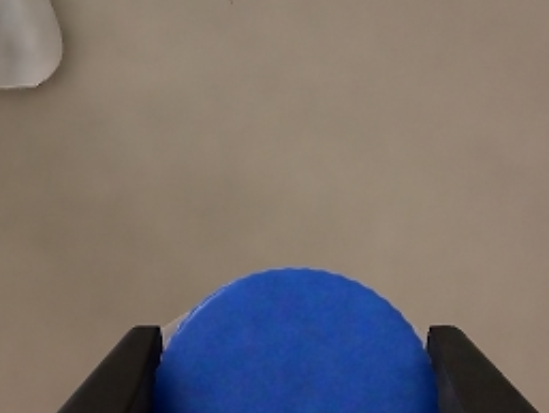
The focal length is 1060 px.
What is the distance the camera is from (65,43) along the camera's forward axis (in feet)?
1.187

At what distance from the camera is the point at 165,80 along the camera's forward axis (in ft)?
1.166

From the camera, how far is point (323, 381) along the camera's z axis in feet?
0.336

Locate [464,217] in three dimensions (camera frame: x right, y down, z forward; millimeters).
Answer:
(60, 4, 333)

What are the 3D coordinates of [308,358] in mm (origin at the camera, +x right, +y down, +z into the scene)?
(3, 15, 104)

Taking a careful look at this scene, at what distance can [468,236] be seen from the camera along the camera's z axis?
0.331 m

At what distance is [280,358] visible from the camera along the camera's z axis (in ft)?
0.340

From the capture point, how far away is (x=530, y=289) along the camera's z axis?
0.323 metres

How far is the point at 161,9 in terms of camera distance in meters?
0.367

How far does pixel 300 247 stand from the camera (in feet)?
1.081

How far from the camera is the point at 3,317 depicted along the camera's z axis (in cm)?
32.1
